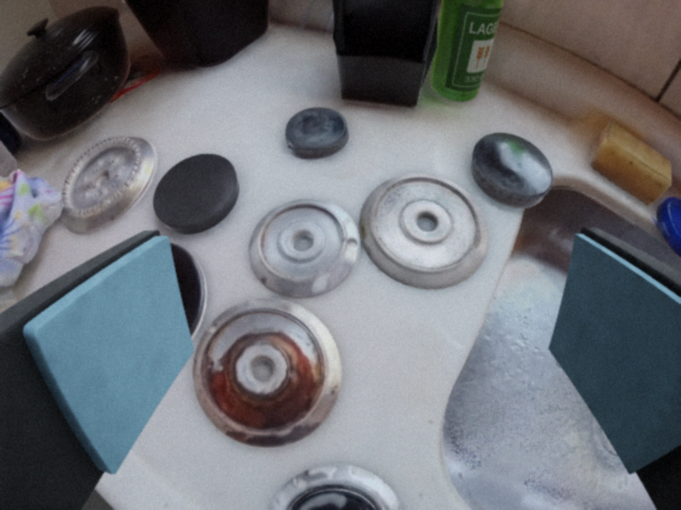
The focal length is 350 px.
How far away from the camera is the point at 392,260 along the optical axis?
26.2cm

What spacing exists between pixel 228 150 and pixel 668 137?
50.8 cm

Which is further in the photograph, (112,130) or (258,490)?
(112,130)

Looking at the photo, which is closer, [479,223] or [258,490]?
[258,490]

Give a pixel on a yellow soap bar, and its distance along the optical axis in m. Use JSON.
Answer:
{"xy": [623, 152], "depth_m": 0.270}

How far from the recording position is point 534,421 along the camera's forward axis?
0.327 metres

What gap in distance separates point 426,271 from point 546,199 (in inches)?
7.60

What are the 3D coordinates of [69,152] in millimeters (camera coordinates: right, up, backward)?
(-363, 138, -360)

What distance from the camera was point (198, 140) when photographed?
0.344 metres

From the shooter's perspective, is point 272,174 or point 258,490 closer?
point 258,490

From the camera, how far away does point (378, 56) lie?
0.977 feet

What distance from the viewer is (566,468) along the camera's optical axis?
299 millimetres

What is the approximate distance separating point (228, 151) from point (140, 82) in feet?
0.784

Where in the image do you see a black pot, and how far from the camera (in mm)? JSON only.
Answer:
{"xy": [106, 65], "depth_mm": 351}

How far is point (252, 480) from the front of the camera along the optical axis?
200 millimetres

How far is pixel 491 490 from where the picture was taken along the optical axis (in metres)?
0.284

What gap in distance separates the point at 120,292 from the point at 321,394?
19.1 centimetres

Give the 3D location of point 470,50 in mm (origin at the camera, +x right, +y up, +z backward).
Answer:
(127, 200, -288)

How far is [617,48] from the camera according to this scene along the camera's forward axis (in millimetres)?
256
